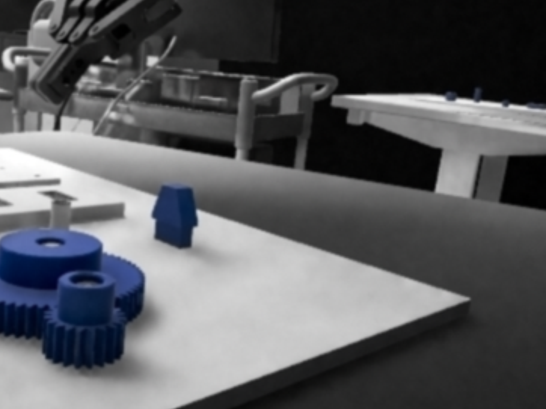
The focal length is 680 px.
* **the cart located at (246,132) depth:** 133.8 cm
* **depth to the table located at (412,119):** 158.6 cm
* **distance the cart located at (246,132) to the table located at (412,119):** 44.6 cm
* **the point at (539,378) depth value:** 22.8 cm
